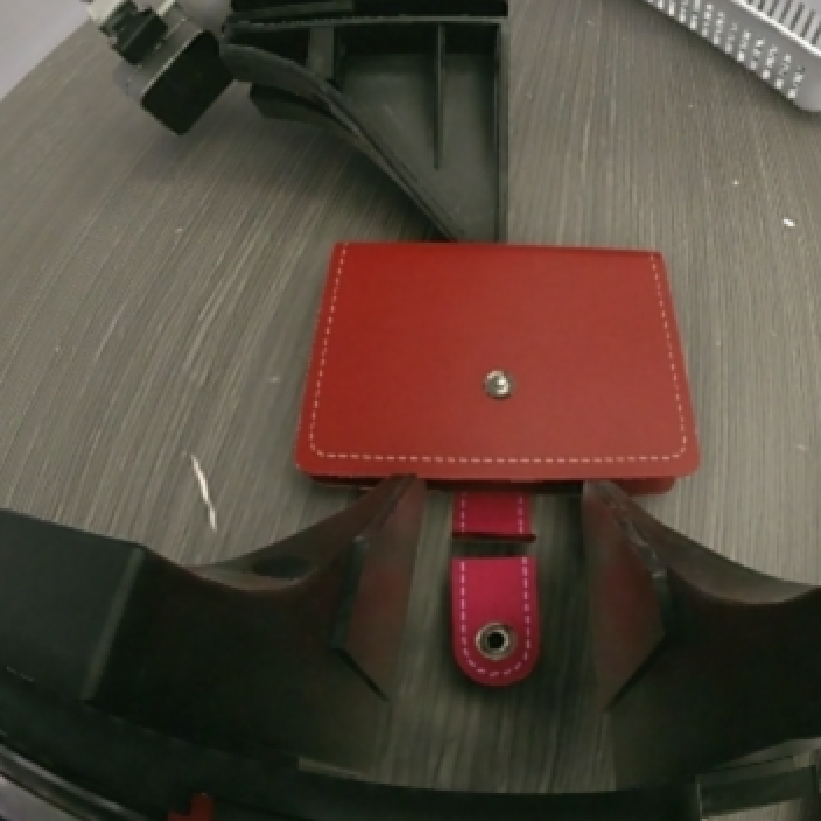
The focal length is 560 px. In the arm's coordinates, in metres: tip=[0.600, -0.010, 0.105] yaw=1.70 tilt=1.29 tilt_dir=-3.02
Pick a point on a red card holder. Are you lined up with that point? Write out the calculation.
Red card holder: at (605, 388)
Spot straight below the gripper: (500, 481)
Error right in the picture ≈ 0.026 m
Error up in the picture ≈ 0.022 m
Picture right, in the arm's axes = (cos(yaw), sin(yaw)) = (cos(1.70), sin(1.70)) = (-0.129, 0.992)
Picture up, in the arm's axes = (-sin(yaw), cos(yaw)) = (-0.992, -0.129)
Move = error right × picture right + error up × picture up = 0.026 × (-0.129, 0.992) + 0.022 × (-0.992, -0.129) = (-0.025, 0.023) m
New position = tip + move = (0.600, -0.010) + (-0.025, 0.023) = (0.575, 0.013) m
Distance to move = √((-0.025)² + 0.023²) = 0.034 m
Lined up (within 0.02 m)? 0.034 ≥ 0.02, so no
